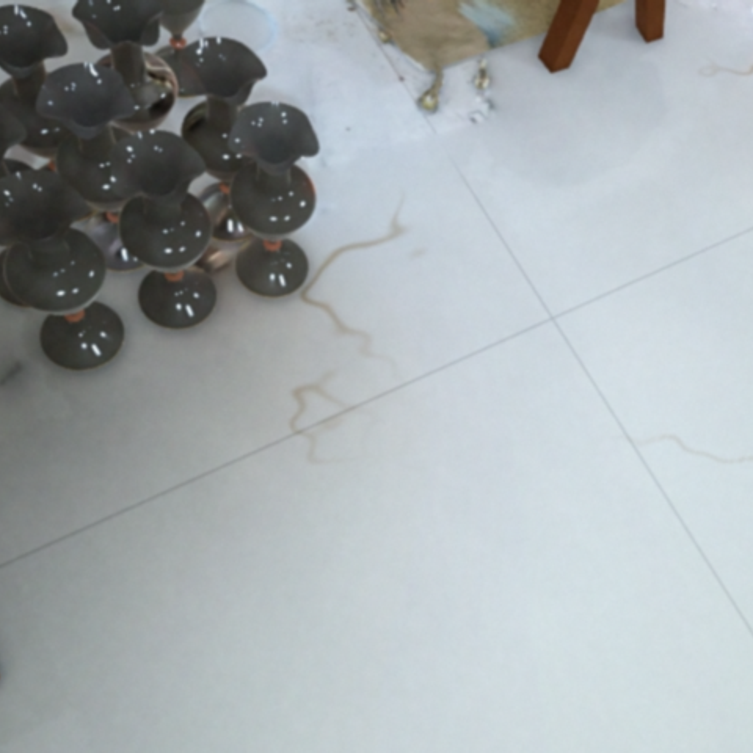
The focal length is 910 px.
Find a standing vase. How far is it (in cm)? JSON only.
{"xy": [265, 200], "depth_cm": 90.6}
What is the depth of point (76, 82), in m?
0.832
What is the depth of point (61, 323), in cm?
94.9
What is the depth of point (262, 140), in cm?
87.2
